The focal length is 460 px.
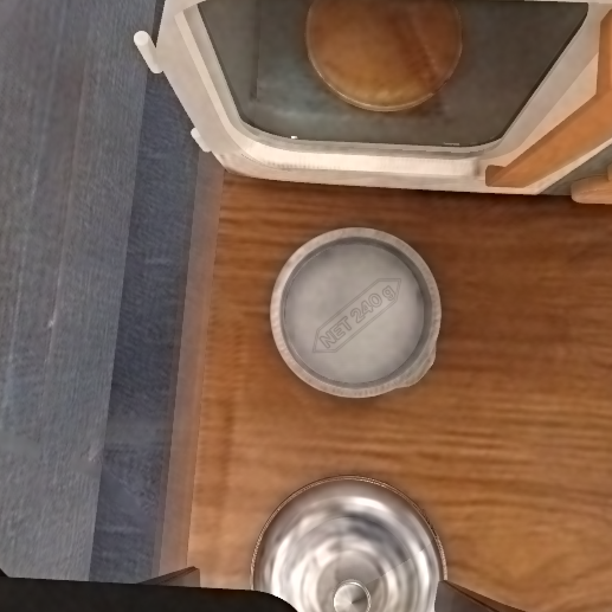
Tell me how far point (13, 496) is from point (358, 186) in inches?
13.62

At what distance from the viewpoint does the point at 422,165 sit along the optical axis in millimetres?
210

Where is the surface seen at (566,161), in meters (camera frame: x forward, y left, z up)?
(0.164, -0.097, 0.053)

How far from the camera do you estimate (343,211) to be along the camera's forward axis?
240 mm

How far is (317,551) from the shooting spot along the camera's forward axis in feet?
0.693

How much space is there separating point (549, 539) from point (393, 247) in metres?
0.165

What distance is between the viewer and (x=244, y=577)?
225 mm

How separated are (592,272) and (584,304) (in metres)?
0.018

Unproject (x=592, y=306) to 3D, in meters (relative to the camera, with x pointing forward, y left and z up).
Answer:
(0.228, -0.149, 0.000)

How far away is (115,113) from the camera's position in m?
0.477

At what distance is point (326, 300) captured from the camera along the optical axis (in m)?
0.186

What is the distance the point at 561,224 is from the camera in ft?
0.766

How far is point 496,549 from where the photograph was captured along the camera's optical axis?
0.219m

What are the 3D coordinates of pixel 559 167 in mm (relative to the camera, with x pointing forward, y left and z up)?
(171, -99, 53)

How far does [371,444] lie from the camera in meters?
0.227
